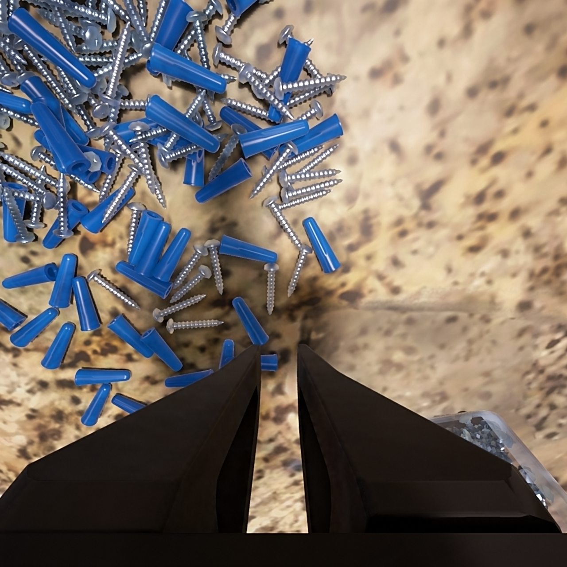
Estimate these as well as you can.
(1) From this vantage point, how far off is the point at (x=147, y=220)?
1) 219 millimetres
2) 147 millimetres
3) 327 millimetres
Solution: 2
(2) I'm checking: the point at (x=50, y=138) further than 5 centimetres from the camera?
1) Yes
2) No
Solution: 1
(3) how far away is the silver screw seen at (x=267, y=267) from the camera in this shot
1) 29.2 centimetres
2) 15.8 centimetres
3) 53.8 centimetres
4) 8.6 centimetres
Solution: 2
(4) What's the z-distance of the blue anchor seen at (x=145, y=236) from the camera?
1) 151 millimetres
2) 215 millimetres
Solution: 1
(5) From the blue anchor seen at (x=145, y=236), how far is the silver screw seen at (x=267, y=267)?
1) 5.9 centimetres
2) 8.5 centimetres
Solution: 1
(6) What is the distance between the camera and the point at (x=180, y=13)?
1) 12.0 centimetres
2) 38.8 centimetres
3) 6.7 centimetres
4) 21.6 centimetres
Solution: 1
